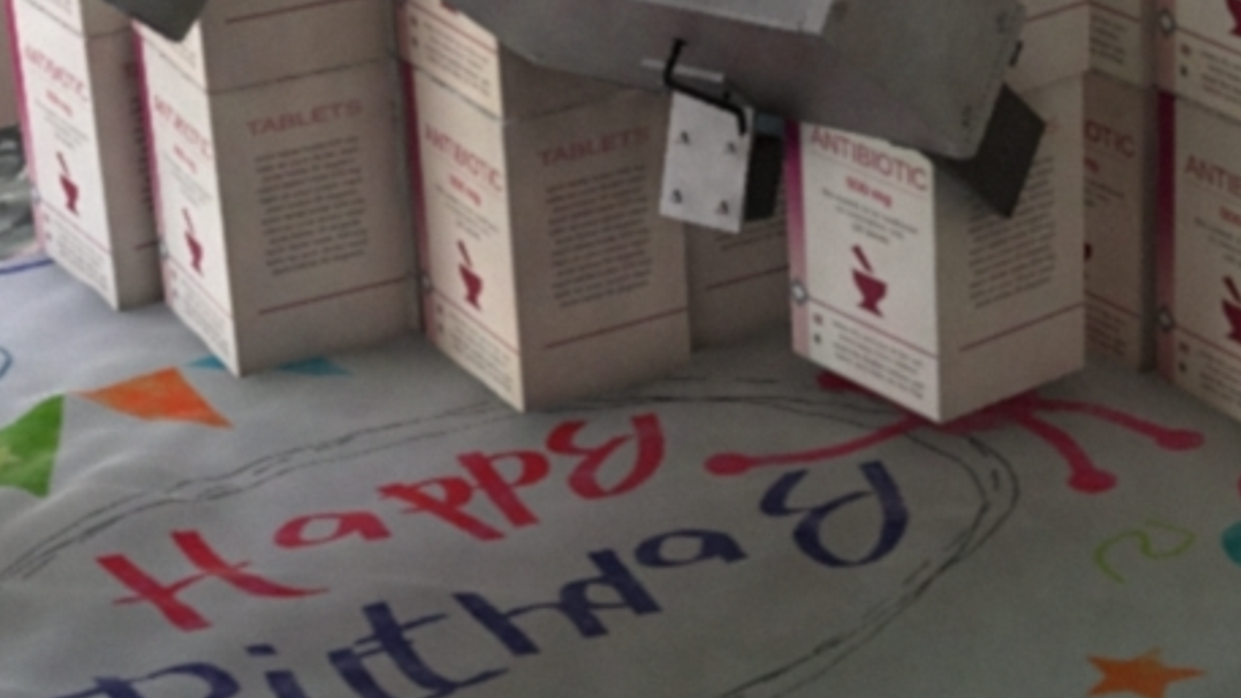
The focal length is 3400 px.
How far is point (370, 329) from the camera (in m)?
1.064
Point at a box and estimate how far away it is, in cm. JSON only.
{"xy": [88, 156], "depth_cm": 108.2}
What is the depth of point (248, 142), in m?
1.022
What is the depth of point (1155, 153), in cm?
100.7
